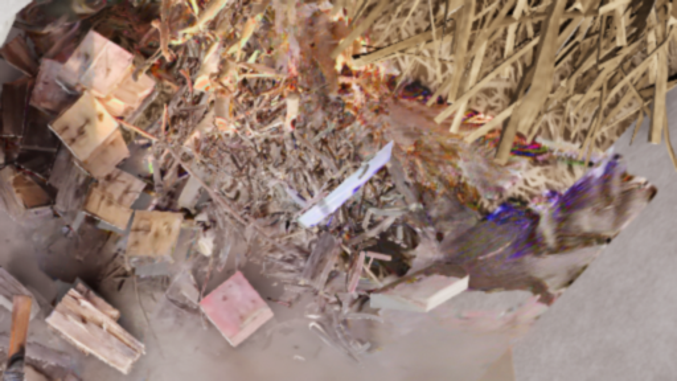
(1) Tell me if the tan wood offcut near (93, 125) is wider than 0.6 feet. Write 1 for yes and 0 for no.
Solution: 0
